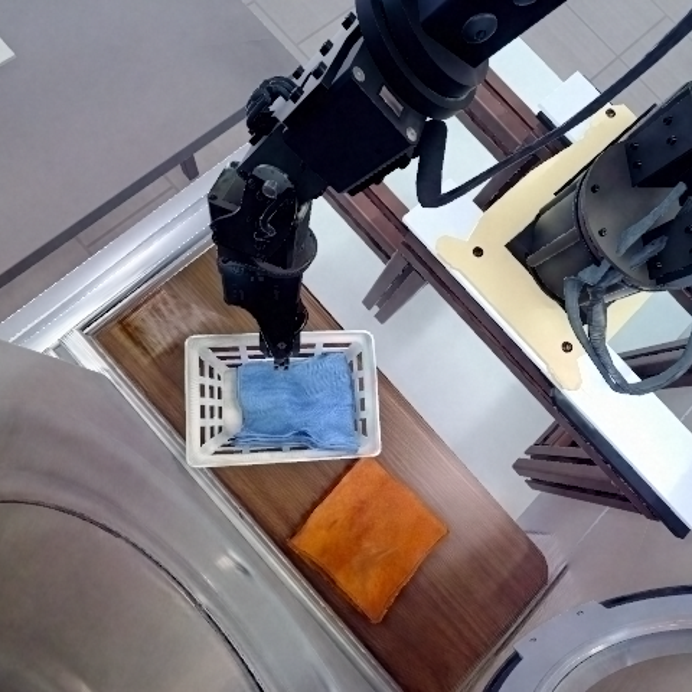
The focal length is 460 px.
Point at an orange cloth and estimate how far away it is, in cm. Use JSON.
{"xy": [379, 537], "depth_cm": 38.1}
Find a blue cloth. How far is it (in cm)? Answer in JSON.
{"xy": [296, 404], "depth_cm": 40.1}
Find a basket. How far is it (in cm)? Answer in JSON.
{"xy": [201, 460], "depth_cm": 34.2}
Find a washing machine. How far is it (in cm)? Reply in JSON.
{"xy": [69, 424], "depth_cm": 22.1}
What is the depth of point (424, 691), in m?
0.382
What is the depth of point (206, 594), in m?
0.288
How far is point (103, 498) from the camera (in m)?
0.256
